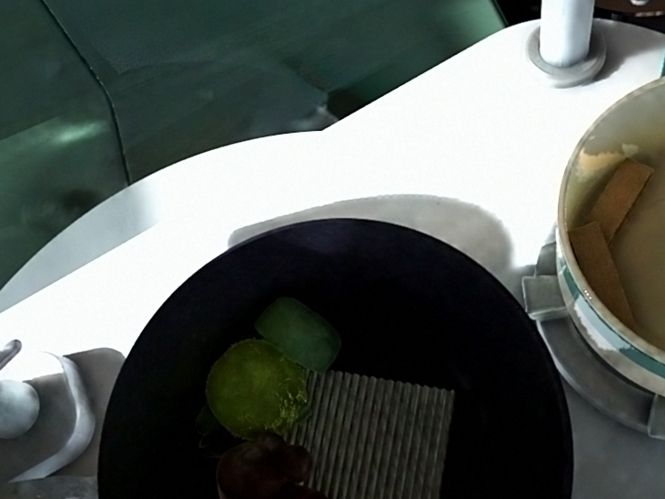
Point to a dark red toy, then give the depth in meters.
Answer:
[254, 490], 0.277 meters

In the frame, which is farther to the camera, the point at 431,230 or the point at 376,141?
the point at 376,141

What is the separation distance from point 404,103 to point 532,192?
90 mm

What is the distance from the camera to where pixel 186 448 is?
1.033ft

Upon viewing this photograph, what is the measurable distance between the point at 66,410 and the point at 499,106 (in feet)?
0.90

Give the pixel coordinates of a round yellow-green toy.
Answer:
[239,385]

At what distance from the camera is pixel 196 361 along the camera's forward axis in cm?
31.8

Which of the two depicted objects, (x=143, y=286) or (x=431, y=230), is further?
(x=143, y=286)

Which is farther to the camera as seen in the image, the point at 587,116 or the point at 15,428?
the point at 587,116

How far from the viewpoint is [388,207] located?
391mm

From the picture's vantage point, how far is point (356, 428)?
311mm

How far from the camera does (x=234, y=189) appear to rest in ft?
1.37

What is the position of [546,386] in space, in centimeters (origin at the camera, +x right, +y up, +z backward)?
(7.5, -4.8, -26.0)

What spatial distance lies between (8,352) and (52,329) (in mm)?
70

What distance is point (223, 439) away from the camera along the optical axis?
31.0 cm

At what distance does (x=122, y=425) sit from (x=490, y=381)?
14.8 cm

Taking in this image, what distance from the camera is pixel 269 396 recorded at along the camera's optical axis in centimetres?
29.6

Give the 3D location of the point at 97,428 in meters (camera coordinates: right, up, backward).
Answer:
(-0.121, -0.092, -0.380)

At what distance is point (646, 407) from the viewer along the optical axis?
0.31m
